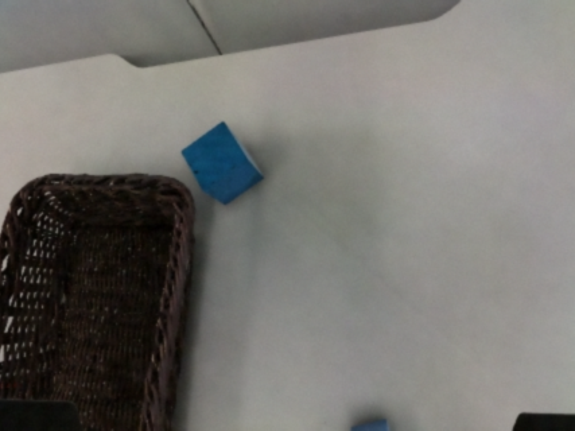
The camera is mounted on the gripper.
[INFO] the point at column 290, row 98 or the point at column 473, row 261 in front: the point at column 473, row 261
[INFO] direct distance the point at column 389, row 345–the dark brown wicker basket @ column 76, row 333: 302 millimetres
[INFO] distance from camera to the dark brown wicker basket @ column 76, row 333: 338 millimetres
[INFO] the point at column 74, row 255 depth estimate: 354 millimetres
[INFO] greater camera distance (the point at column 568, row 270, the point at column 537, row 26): the point at column 537, row 26
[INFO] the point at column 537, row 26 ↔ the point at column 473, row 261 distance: 228 millimetres
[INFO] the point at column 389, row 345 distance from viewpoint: 283 millimetres
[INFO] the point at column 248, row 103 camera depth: 370 millimetres
